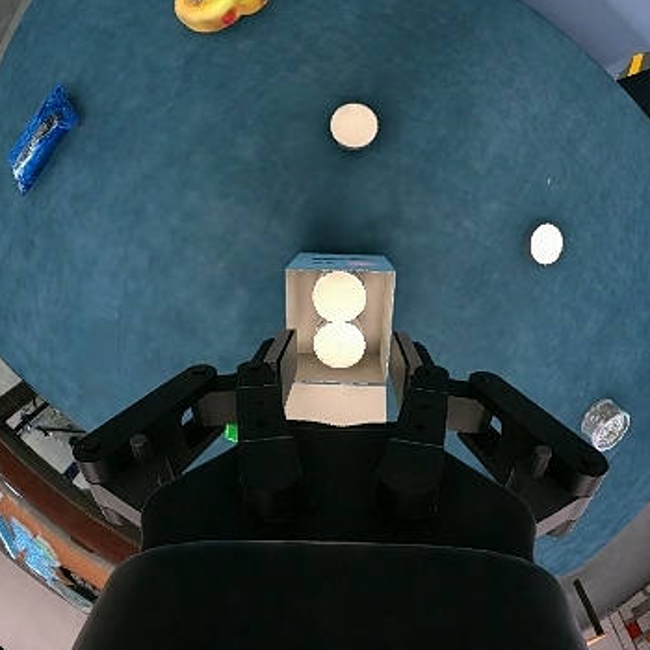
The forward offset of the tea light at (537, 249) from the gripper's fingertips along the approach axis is 13 centimeters.
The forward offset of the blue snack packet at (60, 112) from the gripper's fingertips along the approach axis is 12 centimeters.
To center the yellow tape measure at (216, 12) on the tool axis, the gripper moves 11 centimeters left and 24 centimeters up.
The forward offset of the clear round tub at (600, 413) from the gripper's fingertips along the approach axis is 13 centimeters.
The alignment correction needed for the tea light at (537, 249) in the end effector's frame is 17 centimeters right and 4 centimeters up.
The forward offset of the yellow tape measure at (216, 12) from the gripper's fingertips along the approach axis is 11 centimeters.
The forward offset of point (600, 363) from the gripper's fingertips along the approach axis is 15 centimeters.
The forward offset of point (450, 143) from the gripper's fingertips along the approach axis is 15 centimeters.
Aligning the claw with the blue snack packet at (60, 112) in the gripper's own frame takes 29 centimeters left and 19 centimeters up.
